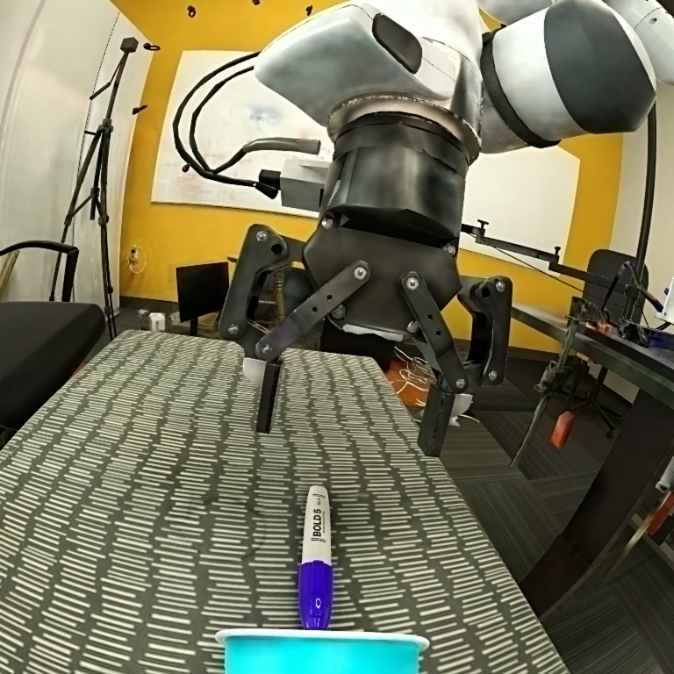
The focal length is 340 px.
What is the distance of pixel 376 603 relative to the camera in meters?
0.175

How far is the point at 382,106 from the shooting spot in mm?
132

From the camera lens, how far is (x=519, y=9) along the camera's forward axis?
193 millimetres

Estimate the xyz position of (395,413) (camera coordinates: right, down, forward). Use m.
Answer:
(0.078, 0.103, 0.435)

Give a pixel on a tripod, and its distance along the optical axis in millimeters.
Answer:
(105, 127), 954 millimeters

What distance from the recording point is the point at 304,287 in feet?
6.952

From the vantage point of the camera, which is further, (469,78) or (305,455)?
(305,455)

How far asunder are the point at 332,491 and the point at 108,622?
213 mm

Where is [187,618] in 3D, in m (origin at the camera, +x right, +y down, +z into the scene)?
(-0.090, 0.169, 0.137)

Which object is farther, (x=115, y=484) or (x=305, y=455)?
(x=305, y=455)

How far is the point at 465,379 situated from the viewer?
16.4 centimetres

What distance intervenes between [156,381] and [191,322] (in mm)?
1661

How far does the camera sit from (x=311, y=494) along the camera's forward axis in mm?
258

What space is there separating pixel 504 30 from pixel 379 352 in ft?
6.315

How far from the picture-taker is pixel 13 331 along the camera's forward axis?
522 mm

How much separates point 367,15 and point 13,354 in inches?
30.50

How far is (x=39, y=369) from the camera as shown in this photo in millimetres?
477

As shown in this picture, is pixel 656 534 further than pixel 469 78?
Yes
